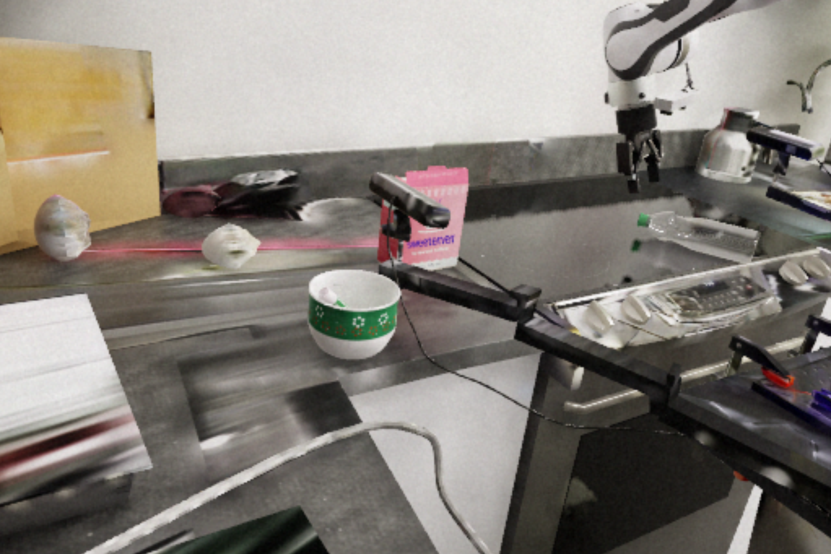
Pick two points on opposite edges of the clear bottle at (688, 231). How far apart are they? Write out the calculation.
True size ≈ 21.3 cm
Edges: (645, 220), (755, 248)
Size in pixels = √((755 - 645)² + (248 - 220)²) = 114 px
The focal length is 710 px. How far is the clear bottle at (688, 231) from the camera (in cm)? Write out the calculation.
Distance from the camera = focal length × true size / size in pixels = 710 × 21.3 / 114 = 132.7 cm
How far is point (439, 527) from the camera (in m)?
1.184
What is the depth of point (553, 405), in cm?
117.2
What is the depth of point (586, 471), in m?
1.306
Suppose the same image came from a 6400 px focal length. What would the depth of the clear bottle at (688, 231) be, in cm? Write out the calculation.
Distance from the camera = focal length × true size / size in pixels = 6400 × 21.3 / 114 = 1195.8 cm
